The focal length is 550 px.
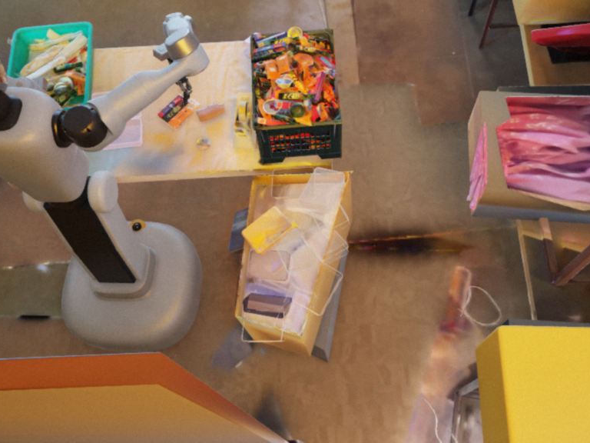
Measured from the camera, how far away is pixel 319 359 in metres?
2.413

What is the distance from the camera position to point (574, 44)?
2025mm

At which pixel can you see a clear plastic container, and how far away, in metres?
[322, 184], 1.915 metres

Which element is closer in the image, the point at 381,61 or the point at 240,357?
the point at 240,357

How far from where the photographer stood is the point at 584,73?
2.029 m

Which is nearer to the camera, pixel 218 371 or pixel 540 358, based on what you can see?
pixel 540 358

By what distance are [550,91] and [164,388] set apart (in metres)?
1.924

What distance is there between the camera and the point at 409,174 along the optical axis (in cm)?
274.4

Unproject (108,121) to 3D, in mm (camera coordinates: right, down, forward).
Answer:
(-500, -270, 1517)

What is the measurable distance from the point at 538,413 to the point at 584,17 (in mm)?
1593

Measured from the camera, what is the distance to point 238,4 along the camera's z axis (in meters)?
3.350

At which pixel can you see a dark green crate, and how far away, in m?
(333, 128), 1.882 m

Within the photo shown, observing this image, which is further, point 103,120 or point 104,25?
point 104,25

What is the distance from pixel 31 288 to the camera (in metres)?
2.684

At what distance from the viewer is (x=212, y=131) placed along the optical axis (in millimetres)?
2137

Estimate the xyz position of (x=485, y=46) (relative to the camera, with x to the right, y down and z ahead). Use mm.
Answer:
(1062, -972, 3028)

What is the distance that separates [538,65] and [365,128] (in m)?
1.002

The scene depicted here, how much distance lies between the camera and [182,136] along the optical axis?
2135 mm

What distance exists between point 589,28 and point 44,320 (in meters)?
2.622
